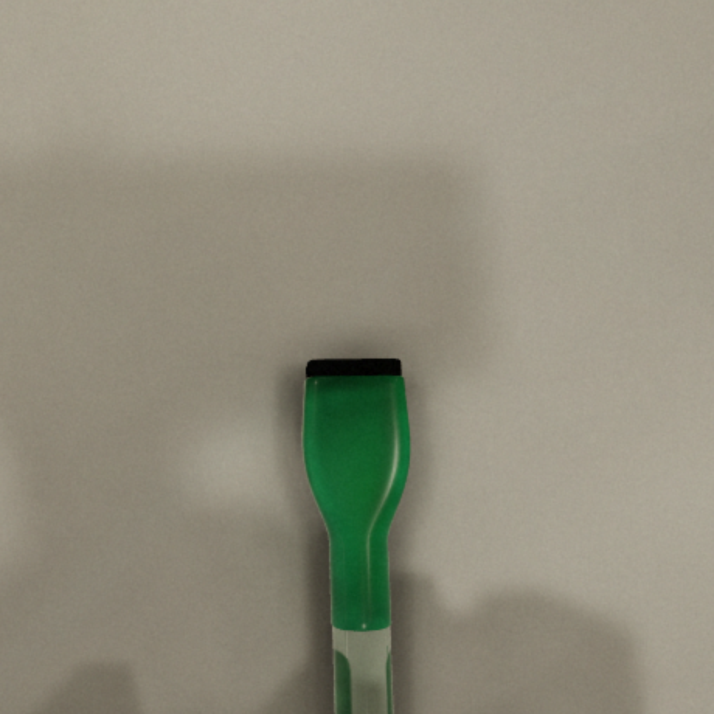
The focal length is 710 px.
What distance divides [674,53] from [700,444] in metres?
0.09

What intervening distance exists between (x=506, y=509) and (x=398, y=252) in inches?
2.19

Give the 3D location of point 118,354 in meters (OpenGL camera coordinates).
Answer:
(-0.049, 0.000, -0.141)

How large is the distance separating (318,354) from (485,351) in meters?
0.03

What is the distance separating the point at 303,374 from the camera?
5.61 inches

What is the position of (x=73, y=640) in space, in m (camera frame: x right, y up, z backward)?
(-0.053, -0.053, -0.131)

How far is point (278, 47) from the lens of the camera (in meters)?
0.15

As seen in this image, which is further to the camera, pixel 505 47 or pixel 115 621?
pixel 505 47

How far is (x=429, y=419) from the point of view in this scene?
14.3 cm

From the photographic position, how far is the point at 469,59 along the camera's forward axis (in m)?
0.16

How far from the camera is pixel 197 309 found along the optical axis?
14.4 cm

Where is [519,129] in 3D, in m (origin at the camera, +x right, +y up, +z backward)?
(0.035, 0.049, -0.155)

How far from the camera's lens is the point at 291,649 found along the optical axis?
0.438 ft

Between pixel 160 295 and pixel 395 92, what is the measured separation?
2.66 inches

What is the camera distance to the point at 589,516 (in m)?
0.14

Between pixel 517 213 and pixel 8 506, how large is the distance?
119mm

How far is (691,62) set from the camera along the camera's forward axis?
16.0 cm

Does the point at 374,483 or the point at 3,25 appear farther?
the point at 3,25

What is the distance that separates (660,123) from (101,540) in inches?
5.71

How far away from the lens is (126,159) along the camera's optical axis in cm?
14.8
